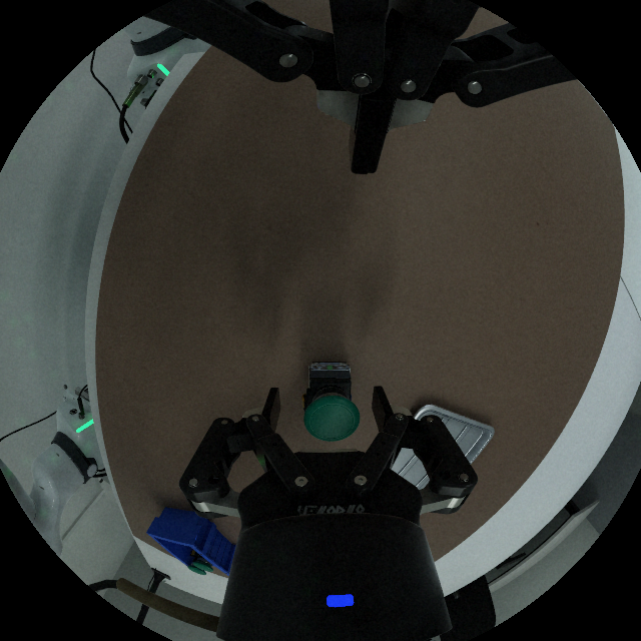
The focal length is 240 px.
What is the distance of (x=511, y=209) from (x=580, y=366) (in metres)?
0.31

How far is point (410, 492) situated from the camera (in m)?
0.08

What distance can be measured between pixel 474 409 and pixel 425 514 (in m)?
0.22

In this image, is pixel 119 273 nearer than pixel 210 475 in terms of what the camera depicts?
No

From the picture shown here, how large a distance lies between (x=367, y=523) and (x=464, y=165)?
29.7 centimetres

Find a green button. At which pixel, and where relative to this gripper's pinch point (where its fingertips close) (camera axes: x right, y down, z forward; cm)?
(333, 405), offset (0.4, -0.1, -3.4)

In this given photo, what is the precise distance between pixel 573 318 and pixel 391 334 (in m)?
0.31

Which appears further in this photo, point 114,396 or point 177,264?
point 114,396

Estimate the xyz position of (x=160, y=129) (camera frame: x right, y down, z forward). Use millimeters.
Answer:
(-188, -224, 178)

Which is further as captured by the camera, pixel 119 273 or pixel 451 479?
pixel 119 273

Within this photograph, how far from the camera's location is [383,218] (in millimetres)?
205

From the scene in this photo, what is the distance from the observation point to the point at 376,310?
0.732 feet

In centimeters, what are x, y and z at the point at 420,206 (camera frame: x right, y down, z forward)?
(9.5, -10.9, 20.2)

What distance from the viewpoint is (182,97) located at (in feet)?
0.56

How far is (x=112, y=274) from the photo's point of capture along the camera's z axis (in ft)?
0.70

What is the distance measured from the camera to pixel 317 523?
0.173ft

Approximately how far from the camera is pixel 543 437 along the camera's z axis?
267 millimetres

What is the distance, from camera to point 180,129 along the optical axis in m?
0.18
